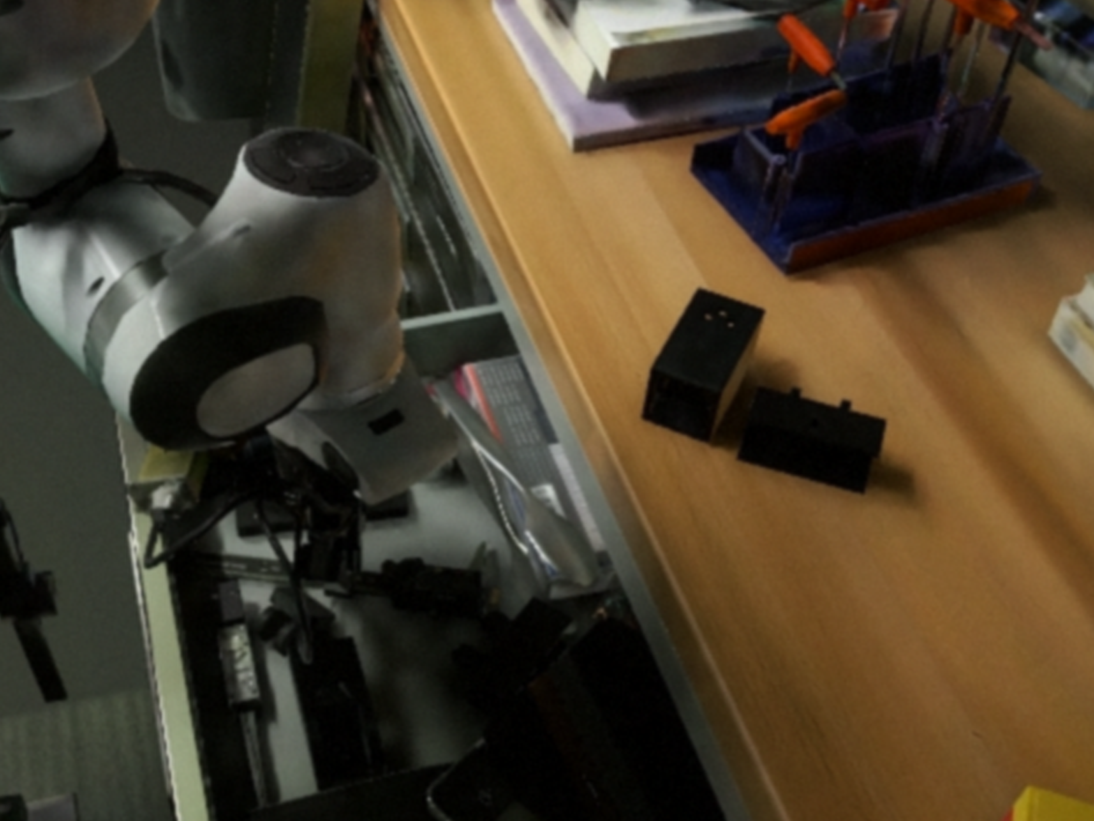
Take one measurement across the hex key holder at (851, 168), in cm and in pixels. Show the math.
Real size ≈ 20.6 cm
Opposite edges: (726, 210), (1005, 117)
Apparent size = sqrt((1005 - 726)^2 + (210 - 117)^2) = 294 px
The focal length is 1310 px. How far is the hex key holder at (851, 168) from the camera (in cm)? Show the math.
Distance = focal length * real size / apparent size = 1310 * 20.6 / 294 = 91.8 cm
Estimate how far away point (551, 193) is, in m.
0.964
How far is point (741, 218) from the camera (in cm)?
92.9
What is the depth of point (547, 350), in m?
0.886
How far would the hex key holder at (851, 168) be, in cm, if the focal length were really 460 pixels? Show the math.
Distance = focal length * real size / apparent size = 460 * 20.6 / 294 = 32.2 cm
